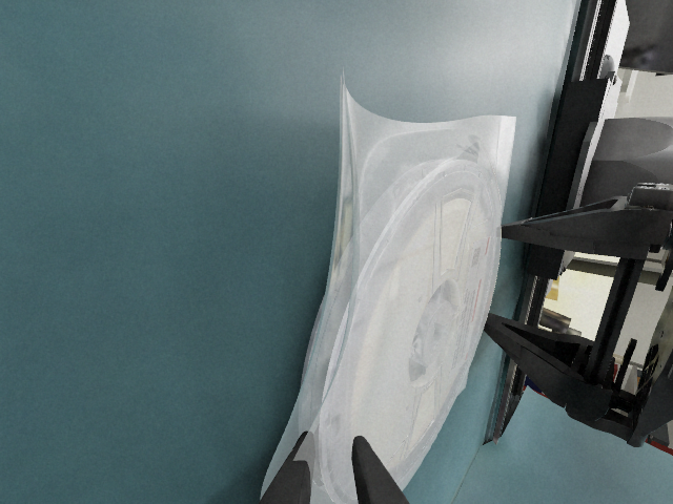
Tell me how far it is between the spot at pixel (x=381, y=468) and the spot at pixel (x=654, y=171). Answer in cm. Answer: My estimate is 34.0cm.
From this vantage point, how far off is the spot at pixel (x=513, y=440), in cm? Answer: Approximately 46.4cm.
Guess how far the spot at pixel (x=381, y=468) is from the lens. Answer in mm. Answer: It's about 88mm away.
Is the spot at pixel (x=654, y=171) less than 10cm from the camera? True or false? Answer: false
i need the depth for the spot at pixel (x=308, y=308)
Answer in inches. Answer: Approximately 3.9in.
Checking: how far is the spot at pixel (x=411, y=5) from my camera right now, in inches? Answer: That's 4.1in.
